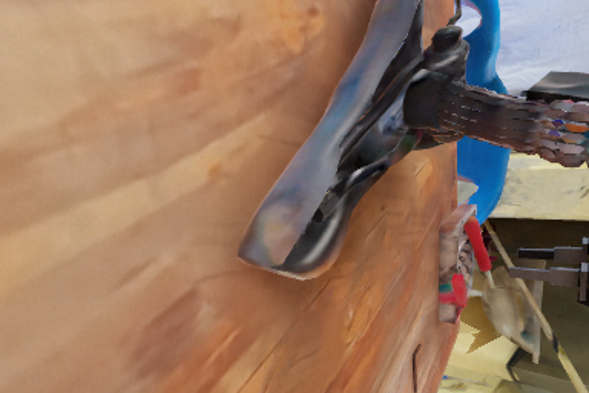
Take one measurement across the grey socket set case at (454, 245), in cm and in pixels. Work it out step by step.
Physical size ≈ 17.5 cm
Edges: (443, 322), (460, 204)
Size in pixels = √((460 - 443)² + (322 - 204)²) = 119 px
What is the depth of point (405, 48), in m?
0.241
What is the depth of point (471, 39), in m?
0.541
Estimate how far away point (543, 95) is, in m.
0.166
